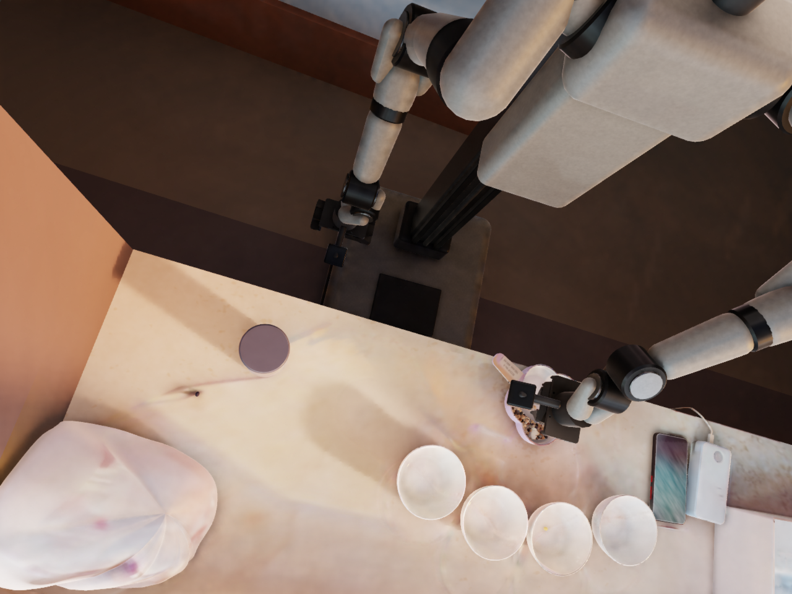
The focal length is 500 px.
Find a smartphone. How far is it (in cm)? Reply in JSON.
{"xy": [668, 446], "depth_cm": 100.3}
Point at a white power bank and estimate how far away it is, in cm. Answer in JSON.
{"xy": [700, 494], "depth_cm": 97.6}
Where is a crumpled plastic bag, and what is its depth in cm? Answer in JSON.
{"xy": [150, 502], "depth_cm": 69.3}
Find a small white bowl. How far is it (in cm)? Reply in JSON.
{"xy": [496, 508], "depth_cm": 90.4}
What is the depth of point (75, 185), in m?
1.55
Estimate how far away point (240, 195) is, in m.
1.66
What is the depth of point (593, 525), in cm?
91.4
